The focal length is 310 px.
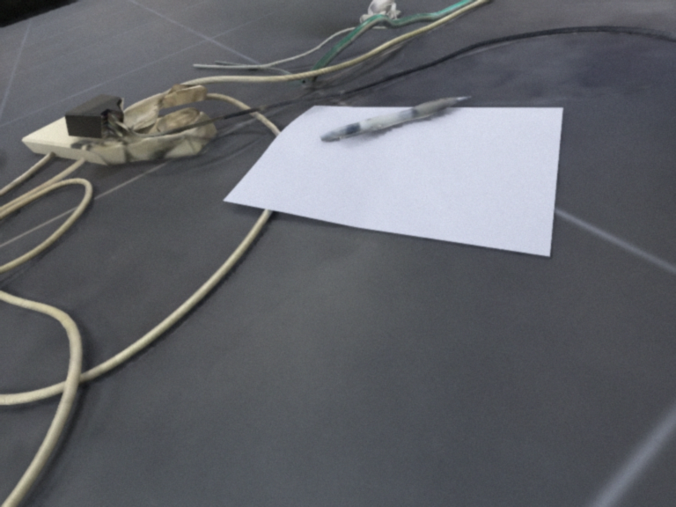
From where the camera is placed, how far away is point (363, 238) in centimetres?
21.9

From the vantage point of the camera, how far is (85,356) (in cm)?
20.2

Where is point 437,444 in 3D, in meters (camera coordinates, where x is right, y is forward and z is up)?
(0.043, 0.136, -0.083)

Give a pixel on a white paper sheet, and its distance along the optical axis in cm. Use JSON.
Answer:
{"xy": [492, 187], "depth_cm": 22.3}

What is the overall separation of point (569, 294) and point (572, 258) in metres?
0.026

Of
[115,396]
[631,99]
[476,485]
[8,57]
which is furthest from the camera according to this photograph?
[8,57]

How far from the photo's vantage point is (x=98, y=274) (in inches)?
9.85

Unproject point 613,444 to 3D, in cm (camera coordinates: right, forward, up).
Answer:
(11.0, 12.5, -7.6)

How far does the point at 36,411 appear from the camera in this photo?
7.24 inches

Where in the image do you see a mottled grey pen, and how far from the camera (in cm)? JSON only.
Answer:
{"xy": [346, 129], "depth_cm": 29.3}

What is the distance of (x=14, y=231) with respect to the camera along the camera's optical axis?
12.46 inches

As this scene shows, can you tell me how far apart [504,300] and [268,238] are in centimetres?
16.3

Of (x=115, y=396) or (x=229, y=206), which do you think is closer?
(x=115, y=396)

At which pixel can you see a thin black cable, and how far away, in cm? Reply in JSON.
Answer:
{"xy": [647, 30], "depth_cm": 31.4}

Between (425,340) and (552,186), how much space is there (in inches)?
5.65

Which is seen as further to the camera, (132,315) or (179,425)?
(132,315)

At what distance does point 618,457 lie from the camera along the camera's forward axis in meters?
0.122

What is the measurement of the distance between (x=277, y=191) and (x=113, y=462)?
0.198 meters

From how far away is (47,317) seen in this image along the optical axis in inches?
9.08

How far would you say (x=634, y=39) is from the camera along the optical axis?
0.317 metres
